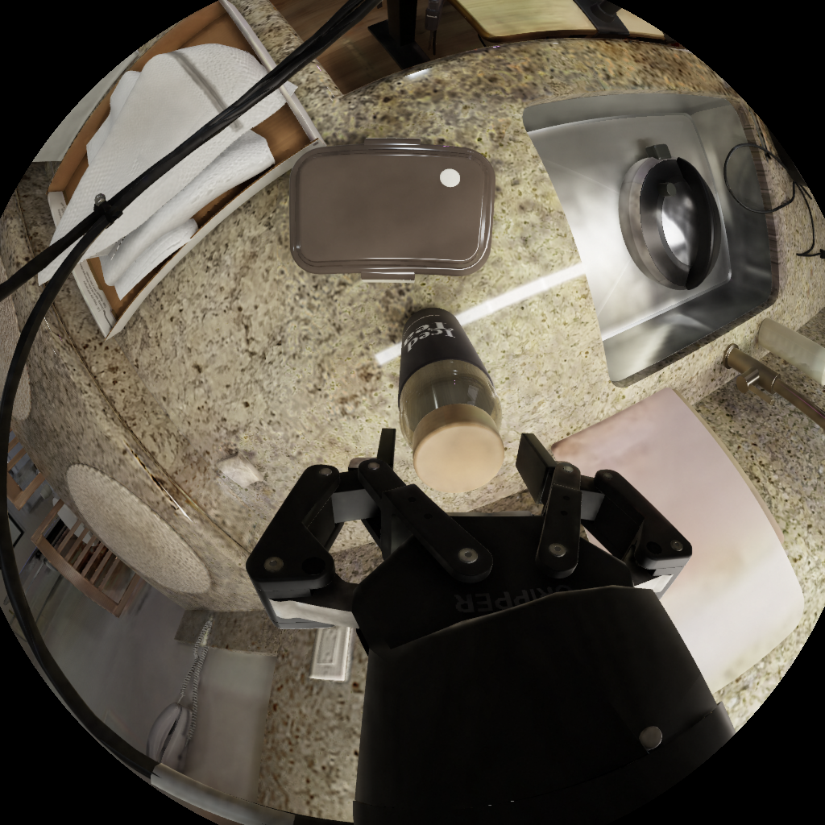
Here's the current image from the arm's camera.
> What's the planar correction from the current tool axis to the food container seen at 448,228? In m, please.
0.007m to the right and 0.138m up.
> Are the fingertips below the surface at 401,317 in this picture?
Yes.
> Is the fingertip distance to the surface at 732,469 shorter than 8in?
No.
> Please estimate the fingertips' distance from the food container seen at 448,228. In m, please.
About 0.182m.
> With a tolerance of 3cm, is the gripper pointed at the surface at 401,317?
No.
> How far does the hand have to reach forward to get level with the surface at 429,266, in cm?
About 13.0cm.
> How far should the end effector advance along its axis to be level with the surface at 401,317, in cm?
About 20.9cm.
